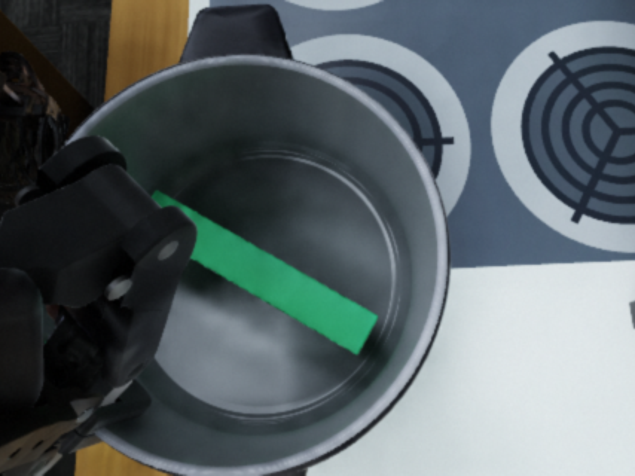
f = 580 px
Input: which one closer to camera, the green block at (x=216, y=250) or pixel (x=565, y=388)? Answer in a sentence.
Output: I'd say the green block at (x=216, y=250).
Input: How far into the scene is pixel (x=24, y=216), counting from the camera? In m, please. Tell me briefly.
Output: 0.094 m.
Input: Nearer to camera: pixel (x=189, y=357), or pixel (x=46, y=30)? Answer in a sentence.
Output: Pretty sure it's pixel (x=189, y=357).
